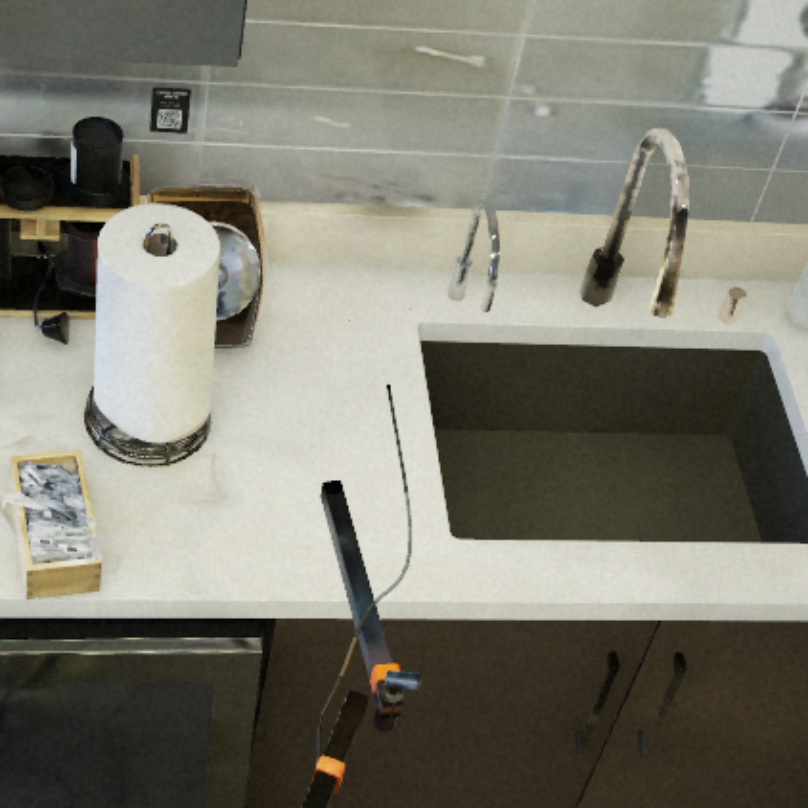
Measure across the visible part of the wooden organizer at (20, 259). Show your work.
Actual span ≈ 22.2 cm
Edge pixels: (18, 317), (25, 155)
Apparent span = √((25 - 18)² + (317 - 155)²) = 162 px
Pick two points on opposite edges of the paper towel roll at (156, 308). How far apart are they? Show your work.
Actual span ≈ 31.1 cm
Edge pixels: (152, 442), (160, 203)
Apparent span = √((160 - 152)² + (442 - 203)²) = 239 px
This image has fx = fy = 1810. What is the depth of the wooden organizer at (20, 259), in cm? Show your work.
Depth = focal length · actual span / apparent span = 1810 · 22.2 / 162 = 248.0 cm
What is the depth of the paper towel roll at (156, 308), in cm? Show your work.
Depth = focal length · actual span / apparent span = 1810 · 31.1 / 239 = 235.5 cm
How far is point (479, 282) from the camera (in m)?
2.621
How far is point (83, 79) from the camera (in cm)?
235.0
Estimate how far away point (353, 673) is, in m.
2.336
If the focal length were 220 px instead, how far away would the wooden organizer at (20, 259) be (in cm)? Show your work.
Depth = focal length · actual span / apparent span = 220 · 22.2 / 162 = 30.1 cm
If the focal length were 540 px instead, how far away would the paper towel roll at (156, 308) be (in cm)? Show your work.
Depth = focal length · actual span / apparent span = 540 · 31.1 / 239 = 70.3 cm
